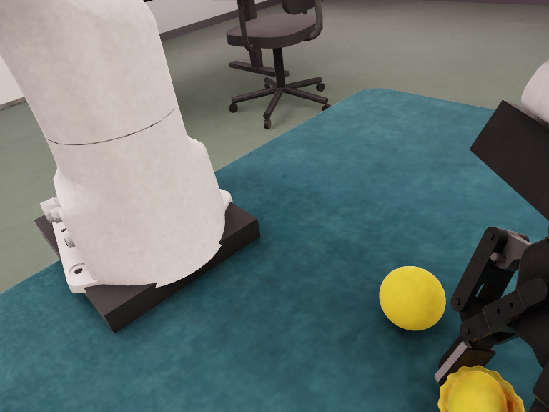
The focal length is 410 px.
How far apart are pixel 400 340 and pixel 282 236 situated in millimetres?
167

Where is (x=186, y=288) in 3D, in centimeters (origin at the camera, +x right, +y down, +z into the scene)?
(-8.4, 8.0, 39.7)

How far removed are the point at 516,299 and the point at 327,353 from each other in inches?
5.93

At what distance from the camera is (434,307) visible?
0.990ft

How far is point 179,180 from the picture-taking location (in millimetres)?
354

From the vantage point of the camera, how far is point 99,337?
0.361 metres

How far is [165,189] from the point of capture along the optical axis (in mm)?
345

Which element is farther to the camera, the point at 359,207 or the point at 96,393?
the point at 359,207

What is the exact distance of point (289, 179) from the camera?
1.747 feet

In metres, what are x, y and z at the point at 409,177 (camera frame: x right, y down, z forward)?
(0.165, -0.035, 0.505)

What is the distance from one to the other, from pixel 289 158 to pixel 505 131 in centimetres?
41.3

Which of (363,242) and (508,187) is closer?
(363,242)

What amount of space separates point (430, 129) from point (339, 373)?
0.415m

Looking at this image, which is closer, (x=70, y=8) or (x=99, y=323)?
(x=70, y=8)

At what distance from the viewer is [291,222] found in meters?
0.460

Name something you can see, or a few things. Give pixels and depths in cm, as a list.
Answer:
- yellow ball [406, 298]: 30.4 cm

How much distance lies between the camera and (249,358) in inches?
12.88

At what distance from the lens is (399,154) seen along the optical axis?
0.553m
